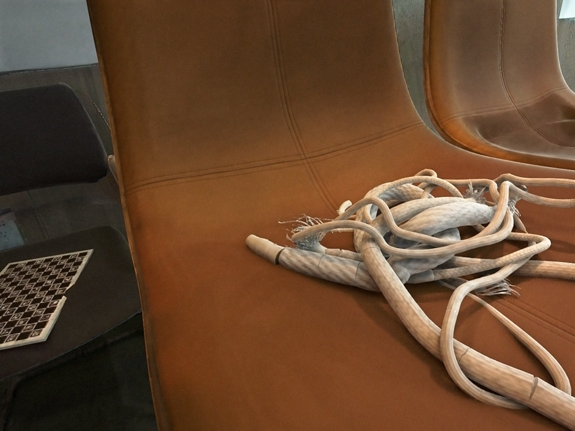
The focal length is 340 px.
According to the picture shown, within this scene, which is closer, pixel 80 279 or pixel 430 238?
pixel 430 238

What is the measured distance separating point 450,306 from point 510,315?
6.7cm

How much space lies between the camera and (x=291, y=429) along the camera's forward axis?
0.135 m

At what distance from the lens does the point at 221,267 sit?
0.267 m

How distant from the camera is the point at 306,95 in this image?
1.403ft

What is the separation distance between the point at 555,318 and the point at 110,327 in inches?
27.67

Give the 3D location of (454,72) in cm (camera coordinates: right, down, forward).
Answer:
(24.5, -21.1, 49.7)

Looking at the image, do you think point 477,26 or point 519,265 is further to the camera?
point 477,26

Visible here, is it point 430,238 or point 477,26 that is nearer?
point 430,238

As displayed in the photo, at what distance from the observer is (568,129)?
576 millimetres

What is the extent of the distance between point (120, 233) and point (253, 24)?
0.761 meters

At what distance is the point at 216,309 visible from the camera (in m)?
0.213

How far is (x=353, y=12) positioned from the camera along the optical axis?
42.8 centimetres

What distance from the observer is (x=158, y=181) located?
0.341 m

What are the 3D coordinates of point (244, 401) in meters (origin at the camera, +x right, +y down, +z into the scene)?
(-0.019, 0.080, 0.146)

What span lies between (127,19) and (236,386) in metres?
0.334

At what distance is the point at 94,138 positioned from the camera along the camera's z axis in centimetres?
92.3
